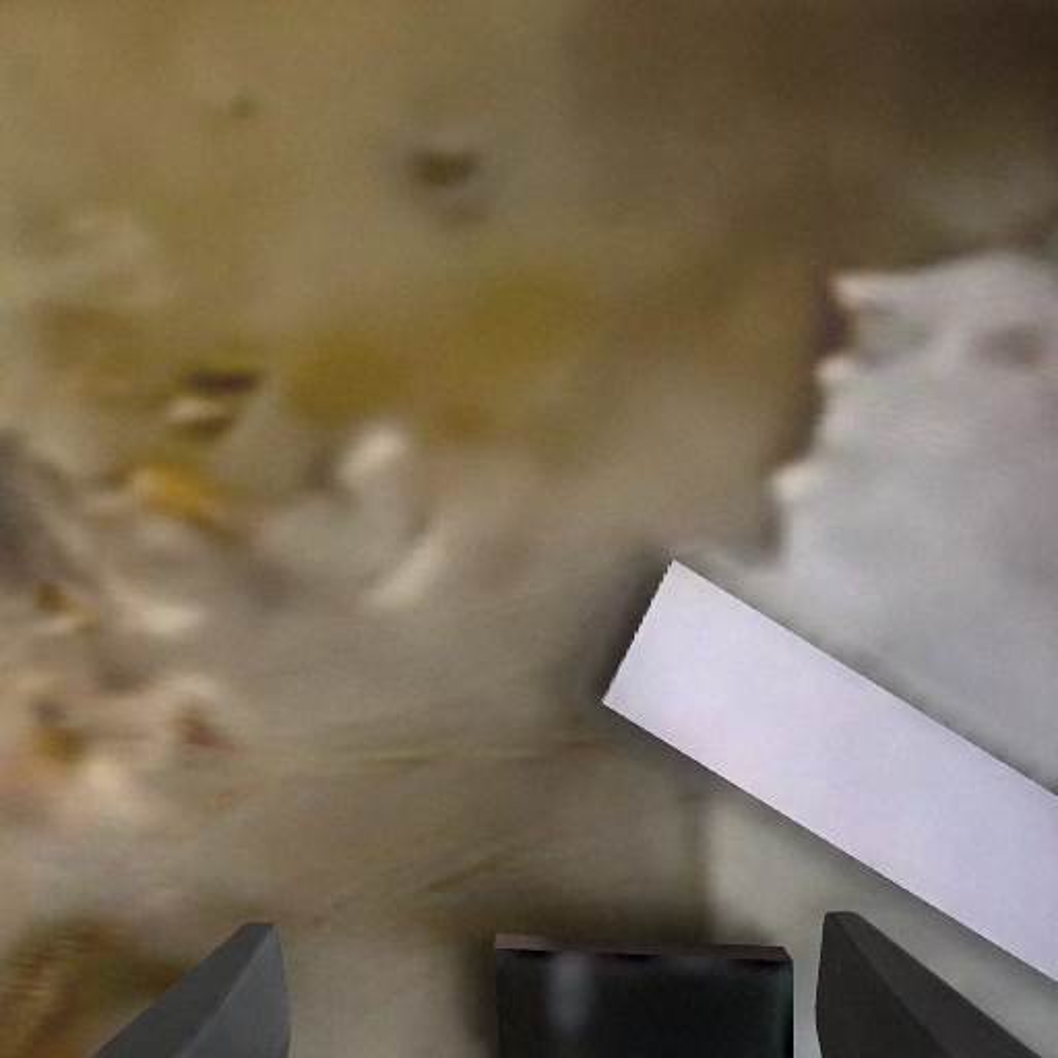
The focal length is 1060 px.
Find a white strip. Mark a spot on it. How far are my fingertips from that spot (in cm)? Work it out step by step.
Where the fingertips would meet: at (551, 967), depth ~ 10.4 cm
White strip: at (827, 747), depth ~ 11.8 cm
Forward = object depth - fingertip depth = 11.8 - 10.4 = 1.4 cm
Right of the fingertips ~ 3.1 cm
Down from the fingertips ~ -1.9 cm
Total distance = sqrt(forward**2 + right**2 + down**2) = sqrt(1.4**2 + 3.1**2 + (-1.9)**2) = 3.9 cm
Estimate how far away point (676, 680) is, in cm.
11.9
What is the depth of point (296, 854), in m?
0.12
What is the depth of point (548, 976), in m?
0.12
